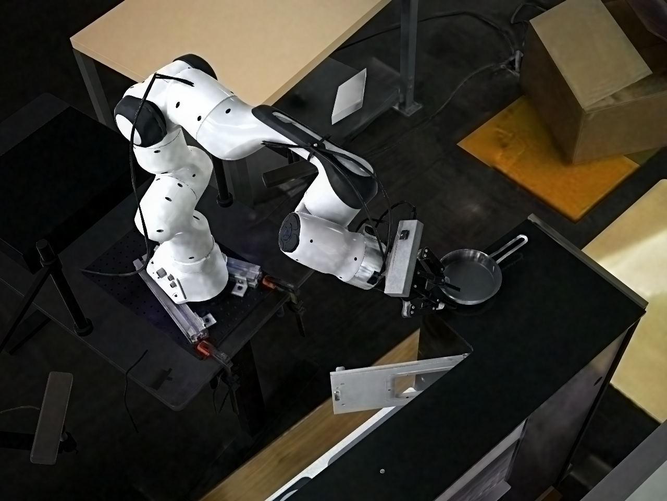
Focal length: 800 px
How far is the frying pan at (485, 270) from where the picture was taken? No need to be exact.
1.5 metres.
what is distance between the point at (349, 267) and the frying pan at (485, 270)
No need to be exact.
0.3 metres.
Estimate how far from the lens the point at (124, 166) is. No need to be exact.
2.3 metres.
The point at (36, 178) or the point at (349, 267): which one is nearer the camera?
The point at (349, 267).
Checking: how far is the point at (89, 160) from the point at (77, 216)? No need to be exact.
0.2 metres.
